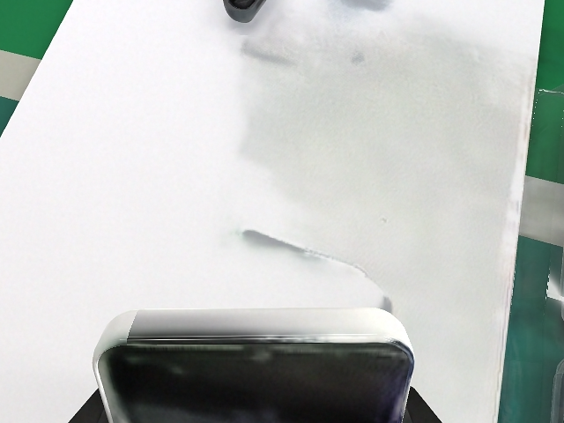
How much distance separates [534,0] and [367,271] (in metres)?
0.232

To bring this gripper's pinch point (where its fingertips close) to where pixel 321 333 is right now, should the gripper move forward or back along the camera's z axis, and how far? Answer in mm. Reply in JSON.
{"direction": "back", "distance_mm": 22}

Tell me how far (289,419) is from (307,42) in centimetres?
24.3

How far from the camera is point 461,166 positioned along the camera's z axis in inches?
10.24

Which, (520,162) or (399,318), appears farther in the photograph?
(520,162)

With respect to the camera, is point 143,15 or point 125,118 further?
point 143,15

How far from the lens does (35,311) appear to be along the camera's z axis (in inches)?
8.85

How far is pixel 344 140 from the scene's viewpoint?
0.861 feet

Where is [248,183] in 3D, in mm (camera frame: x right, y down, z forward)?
(-21, -17, 252)

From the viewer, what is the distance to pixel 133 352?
0.316ft

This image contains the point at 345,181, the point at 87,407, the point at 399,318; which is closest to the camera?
the point at 87,407

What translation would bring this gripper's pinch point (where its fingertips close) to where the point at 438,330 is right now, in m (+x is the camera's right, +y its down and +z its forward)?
(0.095, 0.012, 0.112)

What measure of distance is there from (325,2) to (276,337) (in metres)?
0.267

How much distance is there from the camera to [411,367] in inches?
3.96

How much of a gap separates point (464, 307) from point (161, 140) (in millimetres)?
203

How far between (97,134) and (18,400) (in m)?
0.156

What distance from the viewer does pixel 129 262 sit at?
0.235 m

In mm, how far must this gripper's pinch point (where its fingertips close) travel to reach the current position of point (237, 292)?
115

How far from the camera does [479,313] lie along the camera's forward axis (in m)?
0.234

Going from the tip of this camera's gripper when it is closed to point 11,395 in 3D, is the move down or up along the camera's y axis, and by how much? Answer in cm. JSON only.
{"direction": "down", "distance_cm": 4.3}

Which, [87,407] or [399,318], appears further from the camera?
[399,318]

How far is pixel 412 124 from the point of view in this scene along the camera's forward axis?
26.8 cm

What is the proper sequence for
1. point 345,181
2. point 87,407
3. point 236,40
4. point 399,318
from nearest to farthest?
point 87,407 < point 399,318 < point 345,181 < point 236,40

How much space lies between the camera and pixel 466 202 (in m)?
0.253

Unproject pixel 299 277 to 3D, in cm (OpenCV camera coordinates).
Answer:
(1.0, 3.7, 23.6)

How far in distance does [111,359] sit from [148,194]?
16.2cm

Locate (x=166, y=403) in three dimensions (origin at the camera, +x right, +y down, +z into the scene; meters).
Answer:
(-0.029, 0.049, 0.105)
